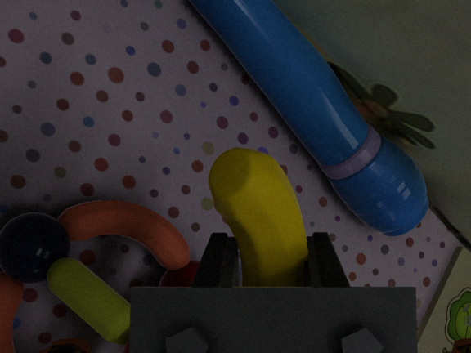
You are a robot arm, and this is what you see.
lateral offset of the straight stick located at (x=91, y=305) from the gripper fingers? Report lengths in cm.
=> My estimate is 8.0 cm left.
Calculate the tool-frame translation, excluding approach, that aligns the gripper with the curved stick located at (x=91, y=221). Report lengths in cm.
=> The gripper should go 8.9 cm left and 4.0 cm down.
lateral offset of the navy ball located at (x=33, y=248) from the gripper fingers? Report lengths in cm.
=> My estimate is 11.0 cm left.
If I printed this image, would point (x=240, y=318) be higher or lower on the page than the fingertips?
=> Point (x=240, y=318) is lower in the image.
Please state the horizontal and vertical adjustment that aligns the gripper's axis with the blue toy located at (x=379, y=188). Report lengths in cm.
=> It's 6.9 cm right and 5.2 cm down.
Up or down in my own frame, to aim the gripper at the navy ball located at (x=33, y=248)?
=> To aim directly at the navy ball located at (x=33, y=248), the end effector must shift, in its own frame, down.
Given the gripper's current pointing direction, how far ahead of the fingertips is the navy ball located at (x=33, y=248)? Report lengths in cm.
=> Still 12.3 cm.
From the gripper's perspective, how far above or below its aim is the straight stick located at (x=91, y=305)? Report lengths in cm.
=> Around 6.4 cm down, I think.
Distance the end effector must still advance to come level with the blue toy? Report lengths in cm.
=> It's 23.8 cm.
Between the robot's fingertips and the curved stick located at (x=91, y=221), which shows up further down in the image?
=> The robot's fingertips are further down in the image.
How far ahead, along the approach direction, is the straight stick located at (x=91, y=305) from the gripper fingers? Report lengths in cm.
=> Approx. 10.4 cm.
